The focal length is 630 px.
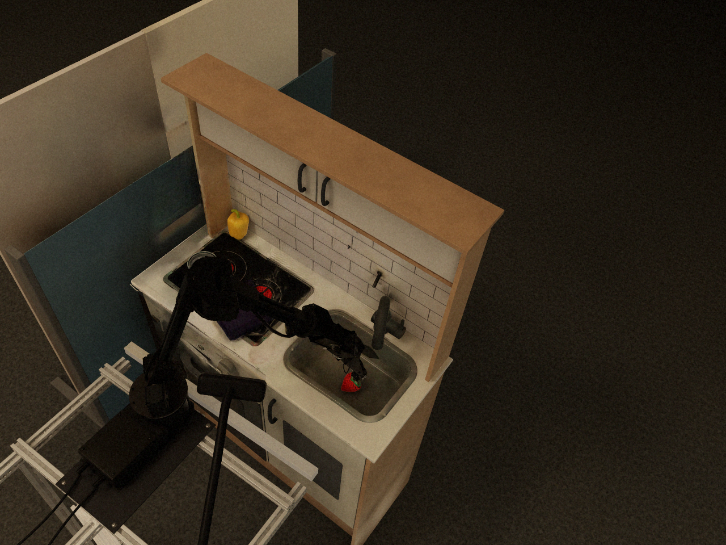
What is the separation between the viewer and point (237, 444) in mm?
1862

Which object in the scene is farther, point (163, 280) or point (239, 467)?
point (163, 280)

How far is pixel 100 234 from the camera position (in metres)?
1.418

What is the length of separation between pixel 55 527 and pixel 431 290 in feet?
4.075

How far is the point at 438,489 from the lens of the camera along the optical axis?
1.826m

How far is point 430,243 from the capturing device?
40.38 inches

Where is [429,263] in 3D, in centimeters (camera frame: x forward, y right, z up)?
(105.8, 11.1, 1.6)

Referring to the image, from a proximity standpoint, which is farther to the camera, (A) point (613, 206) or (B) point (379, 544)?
(A) point (613, 206)

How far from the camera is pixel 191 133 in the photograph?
1.251m

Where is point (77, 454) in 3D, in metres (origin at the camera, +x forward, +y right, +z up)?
(1.815, -0.818, -0.522)

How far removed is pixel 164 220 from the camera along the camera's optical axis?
5.170 feet

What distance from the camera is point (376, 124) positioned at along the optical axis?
2.893m

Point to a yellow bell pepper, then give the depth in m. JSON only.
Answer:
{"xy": [236, 228], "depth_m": 1.436}

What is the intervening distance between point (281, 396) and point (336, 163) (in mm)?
502

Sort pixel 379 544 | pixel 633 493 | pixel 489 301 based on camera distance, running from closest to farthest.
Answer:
pixel 379 544 < pixel 633 493 < pixel 489 301

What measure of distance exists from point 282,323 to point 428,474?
796 mm

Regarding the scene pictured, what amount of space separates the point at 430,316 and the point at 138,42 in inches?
34.72

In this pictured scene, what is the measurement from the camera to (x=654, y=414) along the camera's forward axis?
2034 mm
